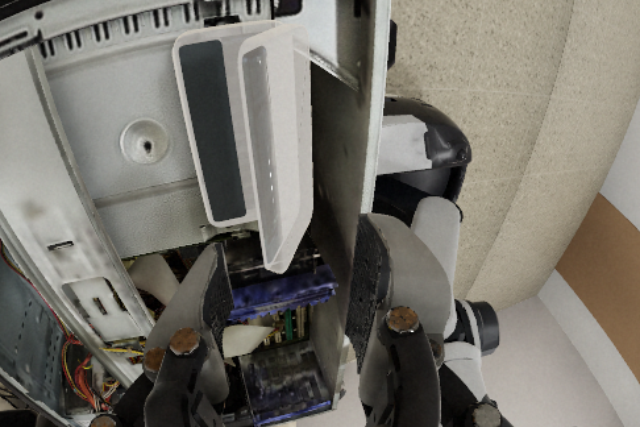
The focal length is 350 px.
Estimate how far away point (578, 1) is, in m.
1.029
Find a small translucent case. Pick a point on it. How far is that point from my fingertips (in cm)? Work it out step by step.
Where the fingertips would meet: pixel (289, 245), depth ≈ 13.2 cm
Small translucent case: pixel (265, 148), depth ≈ 14.3 cm
Ahead = object depth - fingertip depth = 14.3 - 13.2 = 1.1 cm
Right of the fingertips ≈ -1.0 cm
Down from the fingertips ≈ -4.0 cm
Straight-line distance = √(ahead² + right² + down²) = √(1.1² + (-1.0)² + (-4.0)²) = 4.3 cm
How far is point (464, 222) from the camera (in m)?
1.847
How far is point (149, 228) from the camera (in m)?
0.233
